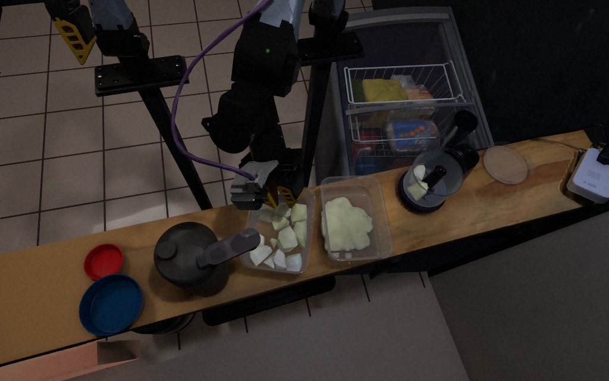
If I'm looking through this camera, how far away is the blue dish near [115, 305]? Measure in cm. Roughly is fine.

about 59 centimeters

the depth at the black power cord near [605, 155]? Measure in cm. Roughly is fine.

about 72 centimeters

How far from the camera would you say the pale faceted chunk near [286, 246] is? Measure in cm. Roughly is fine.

about 64 centimeters

